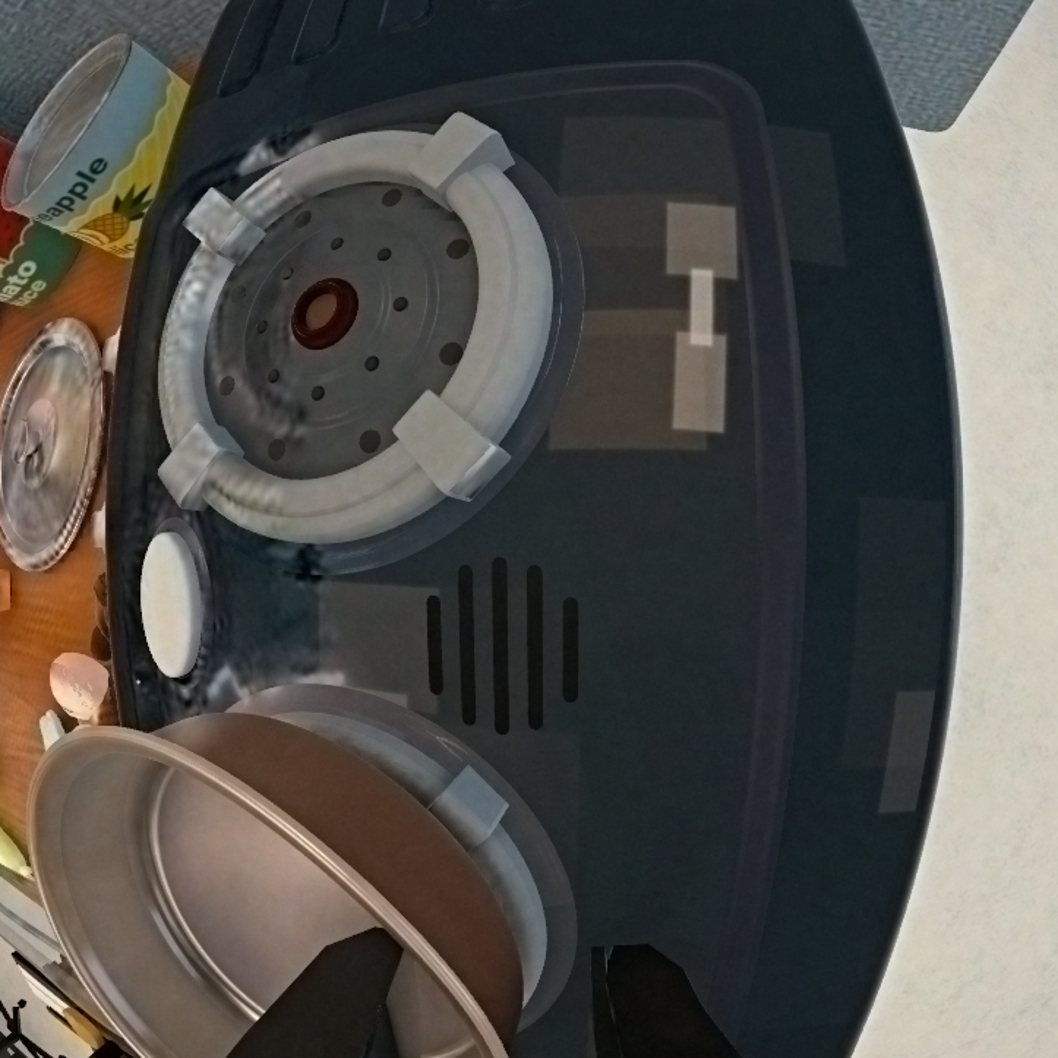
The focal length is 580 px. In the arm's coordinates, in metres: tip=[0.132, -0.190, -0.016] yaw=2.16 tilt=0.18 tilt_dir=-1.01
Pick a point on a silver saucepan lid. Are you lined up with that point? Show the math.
Silver saucepan lid: at (41, 512)
Where the gripper would land: (511, 972)
Error right in the image ≈ -0.202 m
Error up in the image ≈ 0.086 m
Image right, in the arm's axes = (cos(yaw), sin(yaw)) = (cos(2.16), sin(2.16)) = (-0.556, 0.831)
Image up, in the arm's axes = (-sin(yaw), cos(yaw)) = (-0.831, -0.556)
Move = error right · image right + error up · image up = -0.202 · (-0.556, 0.831) + 0.086 · (-0.831, -0.556) = (0.041, -0.216) m
New position = tip + move = (0.132, -0.190) + (0.041, -0.216) = (0.173, -0.406) m
Length of the move = √(0.041² + (-0.216)²) = 0.220 m
Lined up (within 0.02 m)? 0.220 ≥ 0.02, so no
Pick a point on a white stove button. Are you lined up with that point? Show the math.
White stove button: at (176, 616)
Where the gripper would land: (511, 972)
Error right in the image ≈ -0.070 m
Error up in the image ≈ 0.057 m
Image right, in the arm's axes = (cos(yaw), sin(yaw)) = (cos(2.16), sin(2.16)) = (-0.556, 0.831)
Image up, in the arm's axes = (-sin(yaw), cos(yaw)) = (-0.831, -0.556)
Move = error right · image right + error up · image up = -0.070 · (-0.556, 0.831) + 0.057 · (-0.831, -0.556) = (-0.008, -0.090) m
New position = tip + move = (0.132, -0.190) + (-0.008, -0.090) = (0.124, -0.280) m
Length of the move = √((-0.008)² + (-0.090)²) = 0.090 m
Lined up (within 0.02 m)? 0.090 ≥ 0.02, so no
